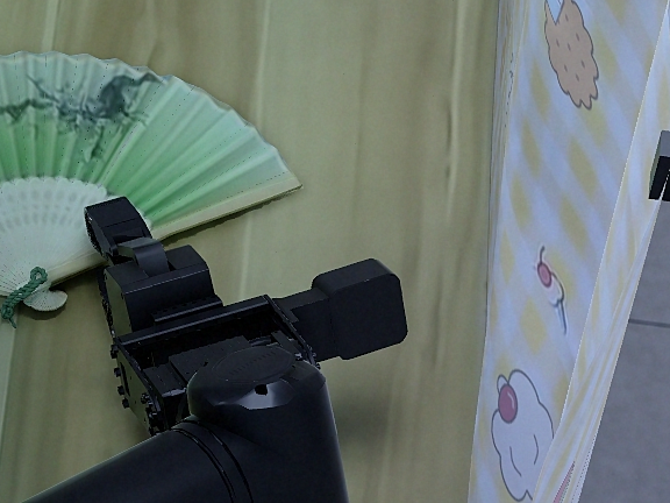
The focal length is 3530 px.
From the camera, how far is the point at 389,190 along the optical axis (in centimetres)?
229.7

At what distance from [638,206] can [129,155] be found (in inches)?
34.31

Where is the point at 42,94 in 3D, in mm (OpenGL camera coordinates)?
(-192, 103, -2314)

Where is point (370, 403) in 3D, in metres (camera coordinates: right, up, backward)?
(0.022, -0.095, -2.210)

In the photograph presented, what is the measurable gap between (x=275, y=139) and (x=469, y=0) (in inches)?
6.96

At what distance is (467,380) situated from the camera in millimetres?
2224

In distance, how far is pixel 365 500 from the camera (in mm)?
2173

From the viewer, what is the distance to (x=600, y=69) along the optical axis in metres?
1.651

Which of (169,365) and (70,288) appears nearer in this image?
(169,365)

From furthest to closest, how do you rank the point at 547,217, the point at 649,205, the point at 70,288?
1. the point at 70,288
2. the point at 547,217
3. the point at 649,205

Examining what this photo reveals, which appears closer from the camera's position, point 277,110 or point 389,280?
point 389,280

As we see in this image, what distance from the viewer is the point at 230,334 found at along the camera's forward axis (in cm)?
207.3

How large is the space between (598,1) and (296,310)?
0.476 metres

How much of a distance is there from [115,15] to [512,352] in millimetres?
595

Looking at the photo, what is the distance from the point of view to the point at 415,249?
227.4cm

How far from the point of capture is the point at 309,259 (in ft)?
7.430

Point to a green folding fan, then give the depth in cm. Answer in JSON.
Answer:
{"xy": [48, 219], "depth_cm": 225.4}

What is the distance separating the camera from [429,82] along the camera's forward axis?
2.346 meters
